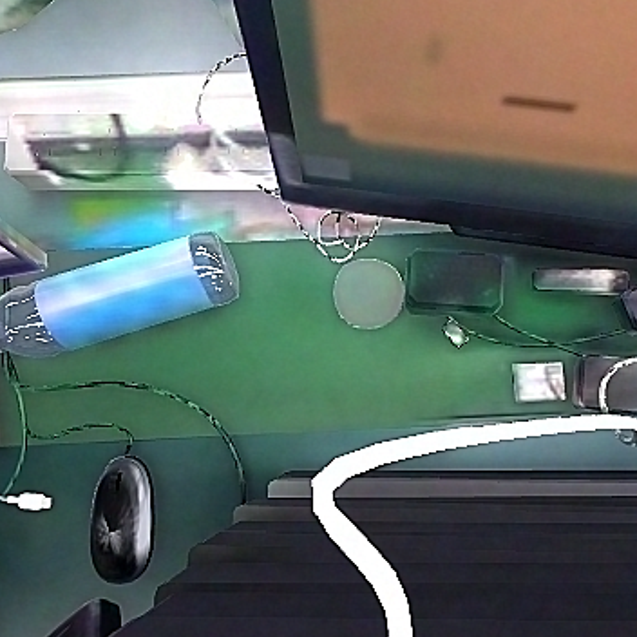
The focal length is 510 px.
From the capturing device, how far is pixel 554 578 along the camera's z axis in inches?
6.25

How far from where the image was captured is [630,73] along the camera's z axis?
0.25 meters

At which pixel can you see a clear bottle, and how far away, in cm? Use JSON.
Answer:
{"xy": [152, 283], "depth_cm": 43.1}

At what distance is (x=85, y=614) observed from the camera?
1.304 ft

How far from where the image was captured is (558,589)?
0.498 feet

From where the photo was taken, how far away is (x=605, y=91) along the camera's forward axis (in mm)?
260

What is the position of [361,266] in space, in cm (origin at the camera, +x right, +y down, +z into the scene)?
(4.9, -3.8, 47.1)

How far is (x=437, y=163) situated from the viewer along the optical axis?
329 millimetres

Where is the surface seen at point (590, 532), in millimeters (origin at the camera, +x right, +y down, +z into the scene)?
(130, 102, 207)

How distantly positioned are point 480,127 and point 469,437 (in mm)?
246

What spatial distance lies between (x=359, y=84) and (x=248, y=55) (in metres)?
0.06

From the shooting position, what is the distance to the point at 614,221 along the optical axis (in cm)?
33.4

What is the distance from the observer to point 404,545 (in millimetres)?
196
